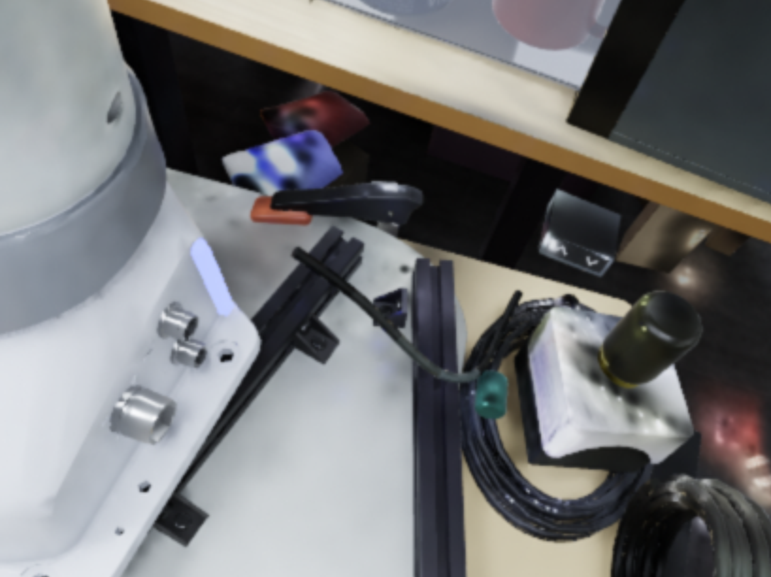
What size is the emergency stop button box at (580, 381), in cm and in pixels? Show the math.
Physical size ≈ 9.3 cm
Endpoints: (516, 381), (678, 381)
Size in pixels = 678 - 516 = 162 px
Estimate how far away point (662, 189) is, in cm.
46.5
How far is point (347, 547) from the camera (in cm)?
35.2
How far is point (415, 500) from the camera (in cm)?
36.3
